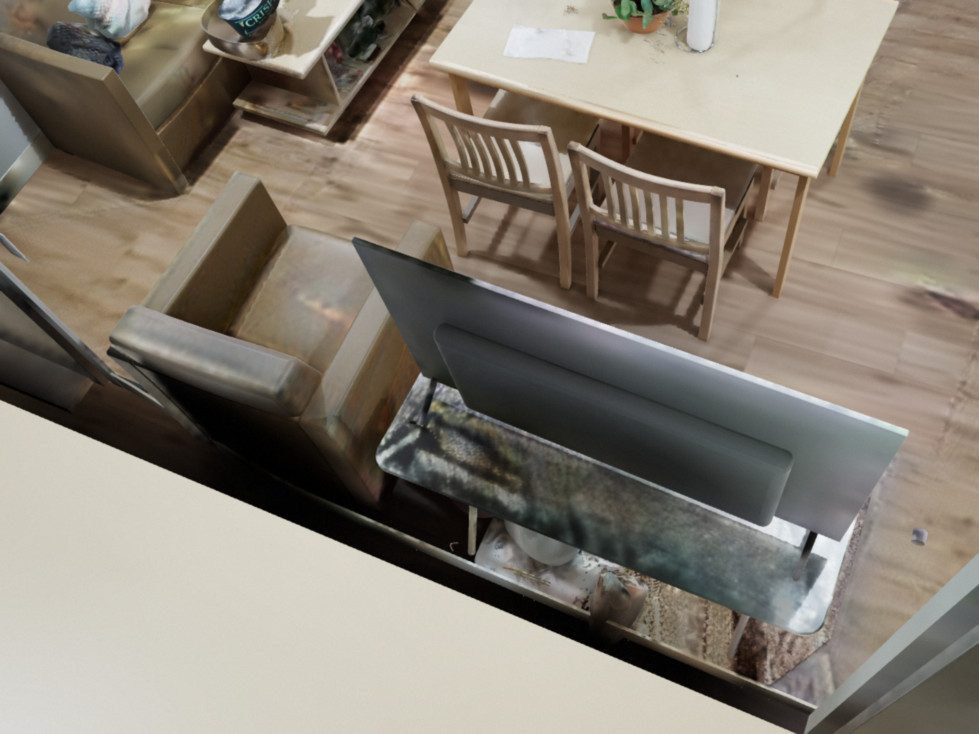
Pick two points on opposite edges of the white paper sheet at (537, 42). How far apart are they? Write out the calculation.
Real size ~ 27.9 cm
Opposite edges: (507, 39), (590, 48)
Size in pixels = sqrt((590 - 507)**2 + (48 - 39)**2) = 83 px
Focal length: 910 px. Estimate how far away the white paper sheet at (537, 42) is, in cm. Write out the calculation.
Distance from the camera = focal length * real size / size in pixels = 910 * 27.9 / 83 = 305.9 cm
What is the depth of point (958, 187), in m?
3.377
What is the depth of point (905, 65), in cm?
369.8
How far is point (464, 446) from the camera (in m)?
2.354
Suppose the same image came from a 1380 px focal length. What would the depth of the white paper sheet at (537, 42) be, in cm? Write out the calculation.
Distance from the camera = focal length * real size / size in pixels = 1380 * 27.9 / 83 = 463.9 cm
